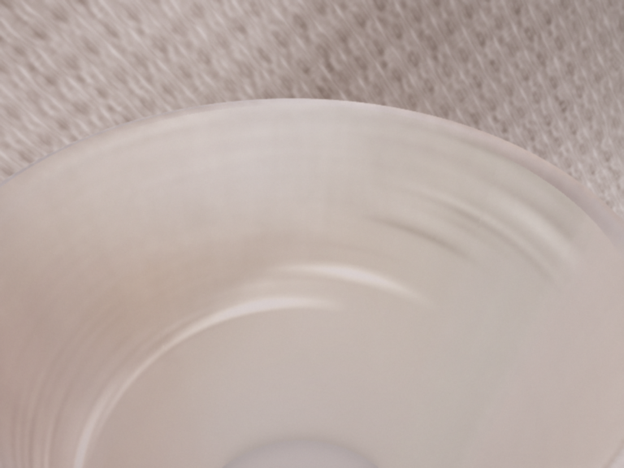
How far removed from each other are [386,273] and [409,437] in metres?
0.037

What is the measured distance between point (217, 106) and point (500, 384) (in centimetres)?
6.0

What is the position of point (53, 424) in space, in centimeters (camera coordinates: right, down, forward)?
(-3.3, 2.5, 6.9)

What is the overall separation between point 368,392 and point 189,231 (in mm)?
52

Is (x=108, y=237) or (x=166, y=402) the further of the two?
(x=166, y=402)

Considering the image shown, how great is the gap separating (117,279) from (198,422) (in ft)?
0.137

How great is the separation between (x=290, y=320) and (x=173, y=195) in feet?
0.119

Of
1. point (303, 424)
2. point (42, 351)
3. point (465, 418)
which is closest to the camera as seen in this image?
point (42, 351)

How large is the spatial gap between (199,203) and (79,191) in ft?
0.065

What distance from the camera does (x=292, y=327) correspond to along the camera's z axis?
106 mm

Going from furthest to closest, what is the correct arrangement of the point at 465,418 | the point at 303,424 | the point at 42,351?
the point at 303,424 → the point at 465,418 → the point at 42,351

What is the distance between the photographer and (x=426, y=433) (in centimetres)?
10.3

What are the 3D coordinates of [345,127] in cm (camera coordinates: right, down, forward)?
(0.5, -1.7, 8.3)

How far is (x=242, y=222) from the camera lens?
9.1 centimetres

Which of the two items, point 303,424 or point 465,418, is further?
point 303,424

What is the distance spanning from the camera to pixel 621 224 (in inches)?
2.28

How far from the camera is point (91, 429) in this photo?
0.259 feet

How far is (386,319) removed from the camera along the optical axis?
99 mm

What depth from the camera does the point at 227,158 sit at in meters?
0.085

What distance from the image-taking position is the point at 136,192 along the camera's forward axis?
7.9cm

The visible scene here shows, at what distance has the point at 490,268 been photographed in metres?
0.079

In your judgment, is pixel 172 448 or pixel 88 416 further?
pixel 172 448

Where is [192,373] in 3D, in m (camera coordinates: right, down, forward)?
(-0.023, 0.027, 0.101)
